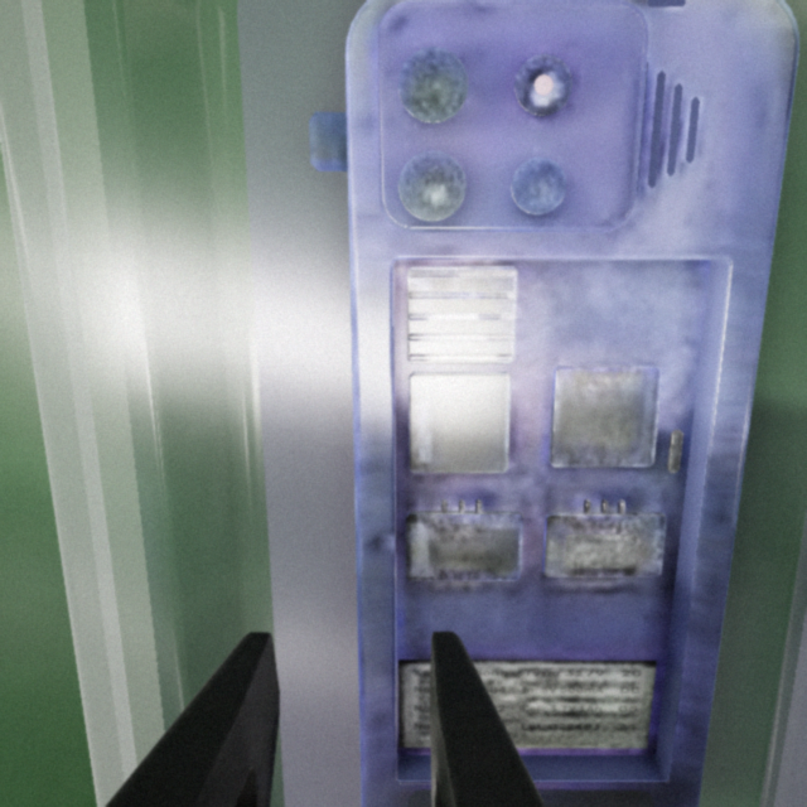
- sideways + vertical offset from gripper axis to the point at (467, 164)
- right 0.014 metres / up 0.058 metres
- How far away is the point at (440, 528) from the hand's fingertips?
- approx. 0.023 metres
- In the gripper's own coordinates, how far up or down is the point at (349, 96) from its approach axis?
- up 0.065 metres
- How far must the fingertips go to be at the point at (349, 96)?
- approx. 0.071 metres
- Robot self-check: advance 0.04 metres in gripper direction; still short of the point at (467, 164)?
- no
